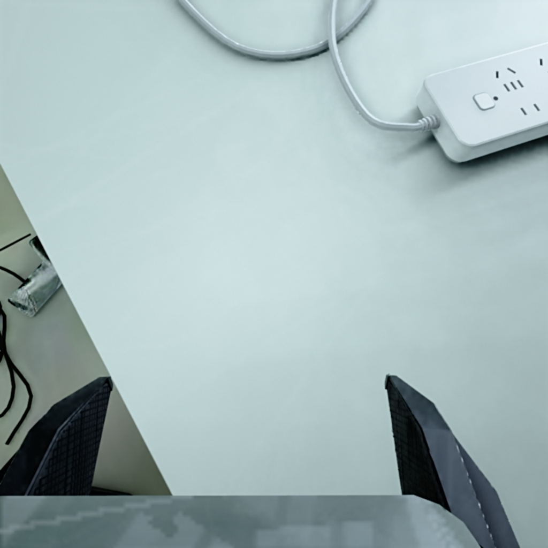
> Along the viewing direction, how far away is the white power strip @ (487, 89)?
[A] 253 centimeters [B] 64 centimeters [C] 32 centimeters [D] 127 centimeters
C
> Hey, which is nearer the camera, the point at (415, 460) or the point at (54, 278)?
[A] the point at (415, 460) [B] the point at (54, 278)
A
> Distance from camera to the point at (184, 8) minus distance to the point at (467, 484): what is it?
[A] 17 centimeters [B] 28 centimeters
B
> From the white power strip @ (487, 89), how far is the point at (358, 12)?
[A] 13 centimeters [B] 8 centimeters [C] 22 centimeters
A
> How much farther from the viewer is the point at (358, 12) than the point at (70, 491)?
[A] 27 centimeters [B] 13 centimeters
A
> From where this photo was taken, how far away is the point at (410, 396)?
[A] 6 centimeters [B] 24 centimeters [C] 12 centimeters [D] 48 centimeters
C
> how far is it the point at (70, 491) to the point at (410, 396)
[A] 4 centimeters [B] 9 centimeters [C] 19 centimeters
B
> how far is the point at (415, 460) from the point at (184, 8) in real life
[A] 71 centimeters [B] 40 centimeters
B
